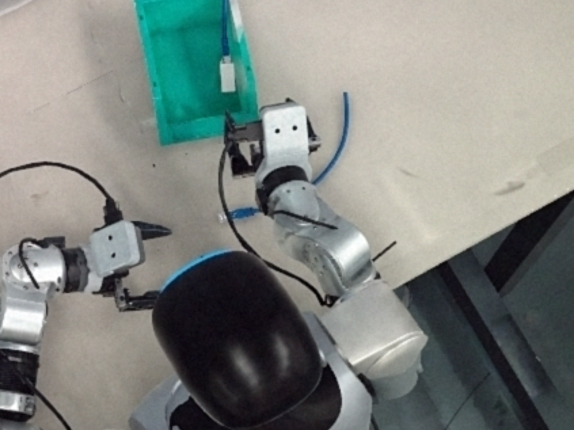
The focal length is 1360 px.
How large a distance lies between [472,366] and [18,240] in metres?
1.035

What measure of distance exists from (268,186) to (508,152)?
1.135 feet

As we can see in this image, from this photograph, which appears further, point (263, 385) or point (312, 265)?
point (312, 265)

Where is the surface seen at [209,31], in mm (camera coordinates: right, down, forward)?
(-96, -227, 1683)

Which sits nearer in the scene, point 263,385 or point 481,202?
point 263,385

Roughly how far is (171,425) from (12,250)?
0.318 meters

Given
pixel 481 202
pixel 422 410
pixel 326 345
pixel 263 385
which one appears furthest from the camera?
pixel 422 410

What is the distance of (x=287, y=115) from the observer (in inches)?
56.60

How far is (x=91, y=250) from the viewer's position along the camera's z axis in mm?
1440

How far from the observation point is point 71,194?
1.606 metres

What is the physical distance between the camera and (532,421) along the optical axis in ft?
7.336

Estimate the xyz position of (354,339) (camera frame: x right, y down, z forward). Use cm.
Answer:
(6.2, 11.4, 125.1)

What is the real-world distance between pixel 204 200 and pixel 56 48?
269mm

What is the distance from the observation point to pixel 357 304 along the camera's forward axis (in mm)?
1269

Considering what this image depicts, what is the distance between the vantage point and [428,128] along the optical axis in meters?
1.663

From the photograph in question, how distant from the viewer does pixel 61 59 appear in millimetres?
1661

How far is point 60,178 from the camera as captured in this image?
5.286 feet

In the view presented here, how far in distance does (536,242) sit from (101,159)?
2.458 feet

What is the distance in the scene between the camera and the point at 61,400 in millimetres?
1526

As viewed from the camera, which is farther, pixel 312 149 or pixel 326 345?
pixel 312 149

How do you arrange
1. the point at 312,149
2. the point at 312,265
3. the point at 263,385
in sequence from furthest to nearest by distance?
the point at 312,149 > the point at 312,265 > the point at 263,385

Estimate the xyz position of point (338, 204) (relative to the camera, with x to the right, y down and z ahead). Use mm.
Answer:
(61, -13, 1624)

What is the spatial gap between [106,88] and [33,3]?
0.149m
